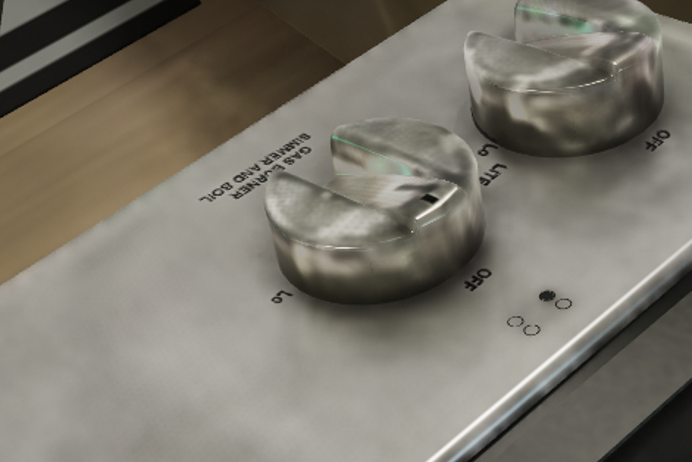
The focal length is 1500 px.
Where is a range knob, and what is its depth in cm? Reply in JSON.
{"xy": [594, 64], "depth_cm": 37.2}
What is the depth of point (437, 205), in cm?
34.0
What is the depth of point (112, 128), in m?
1.689
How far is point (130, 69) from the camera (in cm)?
175.5
